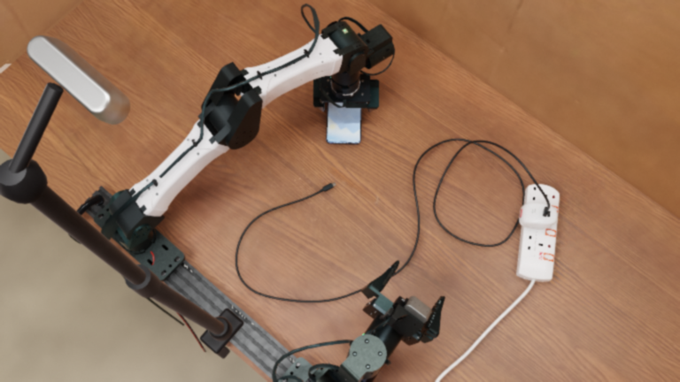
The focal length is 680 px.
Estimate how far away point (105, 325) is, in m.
2.07
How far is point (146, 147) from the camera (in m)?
1.47
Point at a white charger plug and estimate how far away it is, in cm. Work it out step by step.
Position in the image: (529, 210)
Edges: (519, 216), (557, 216)
Size in pixels = 557 − 519 = 38 px
Physical size ≈ 7.3 cm
Depth = focal length × physical size ÷ size in pixels = 680 × 7.3 ÷ 38 = 130.6 cm
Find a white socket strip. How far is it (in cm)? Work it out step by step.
Position in the image: (535, 261)
Edges: (519, 247), (554, 251)
Size in pixels = √((554 − 519)² + (251 − 247)²) = 35 px
Physical size ≈ 7.1 cm
Depth = focal length × physical size ÷ size in pixels = 680 × 7.1 ÷ 35 = 137.9 cm
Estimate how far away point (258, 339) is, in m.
1.30
